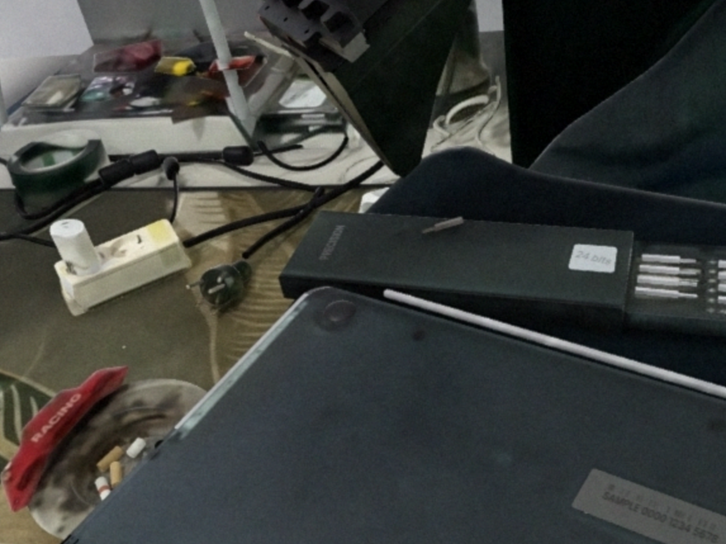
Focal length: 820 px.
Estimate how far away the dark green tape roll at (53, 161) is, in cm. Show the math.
Physical span ≈ 11.3 cm
Edge pixels: (15, 187), (102, 143)
Span in pixels = √((102 − 15)² + (187 − 143)²) = 97 px
Distance from the camera = focal length × physical span ÷ span in pixels = 820 × 11.3 ÷ 97 = 95.5 cm
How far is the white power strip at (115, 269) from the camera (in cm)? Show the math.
Physical span ≈ 12.1 cm
Edge pixels: (66, 290), (180, 242)
Span in pixels = √((180 − 66)² + (290 − 242)²) = 124 px
Distance from the camera = focal length × physical span ÷ span in pixels = 820 × 12.1 ÷ 124 = 80.0 cm
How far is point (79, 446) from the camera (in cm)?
58.0
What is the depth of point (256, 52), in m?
0.961
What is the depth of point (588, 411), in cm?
28.3
